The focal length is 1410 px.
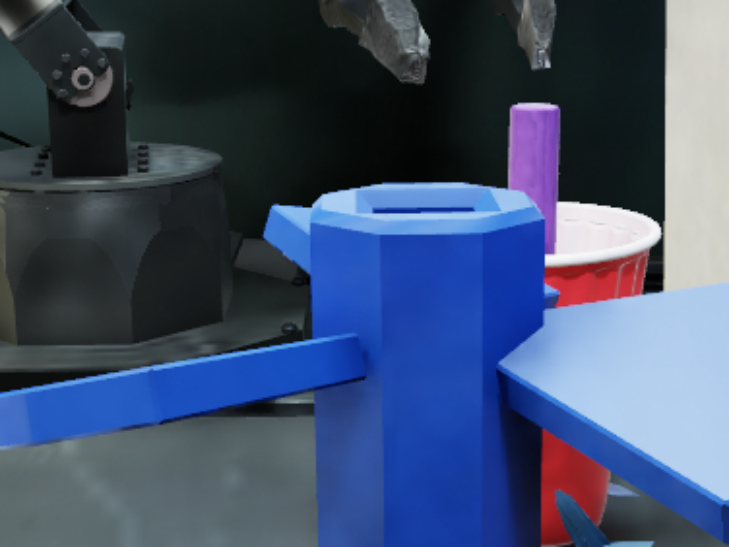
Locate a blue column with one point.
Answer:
(410, 433)

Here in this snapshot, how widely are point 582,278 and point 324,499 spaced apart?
1.102 ft

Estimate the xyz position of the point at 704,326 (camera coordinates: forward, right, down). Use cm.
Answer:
(11.7, 2.9, 0.4)

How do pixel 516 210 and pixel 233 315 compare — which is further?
pixel 233 315

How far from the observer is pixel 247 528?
0.512m

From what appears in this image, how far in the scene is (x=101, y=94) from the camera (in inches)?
25.02

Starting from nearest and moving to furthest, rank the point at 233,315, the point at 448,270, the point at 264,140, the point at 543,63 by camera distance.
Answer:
the point at 448,270
the point at 543,63
the point at 233,315
the point at 264,140

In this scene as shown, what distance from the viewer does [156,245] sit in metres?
0.645

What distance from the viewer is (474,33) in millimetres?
814

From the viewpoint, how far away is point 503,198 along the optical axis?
0.403 ft

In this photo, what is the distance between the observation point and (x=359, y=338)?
11.7 centimetres

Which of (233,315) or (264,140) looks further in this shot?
(264,140)

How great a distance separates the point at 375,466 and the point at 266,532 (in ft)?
1.308

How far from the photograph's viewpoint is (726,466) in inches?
3.95

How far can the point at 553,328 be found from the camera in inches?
4.74

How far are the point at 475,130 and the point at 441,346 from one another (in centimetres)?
72.1

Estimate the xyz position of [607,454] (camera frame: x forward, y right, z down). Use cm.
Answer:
(10.7, 1.9, 1.4)

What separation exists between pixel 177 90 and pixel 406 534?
2.515 ft
